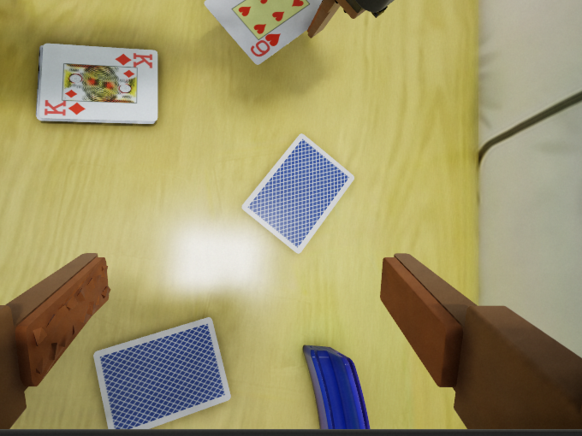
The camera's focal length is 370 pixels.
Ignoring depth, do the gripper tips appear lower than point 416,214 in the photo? Yes
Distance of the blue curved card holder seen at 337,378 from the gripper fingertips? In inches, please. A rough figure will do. 8 inches
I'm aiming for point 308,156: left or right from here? Right
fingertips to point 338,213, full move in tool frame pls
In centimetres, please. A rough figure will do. Right: 7 centimetres, then down: 4 centimetres, then forward: 22 centimetres
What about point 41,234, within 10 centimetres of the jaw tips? No
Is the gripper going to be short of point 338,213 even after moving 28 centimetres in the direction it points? No
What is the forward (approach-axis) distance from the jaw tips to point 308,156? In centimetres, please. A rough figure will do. 23 centimetres
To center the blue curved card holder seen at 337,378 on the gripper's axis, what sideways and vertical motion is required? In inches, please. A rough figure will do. Right: 2 inches, then down: 6 inches
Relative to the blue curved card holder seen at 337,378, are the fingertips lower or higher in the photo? Higher
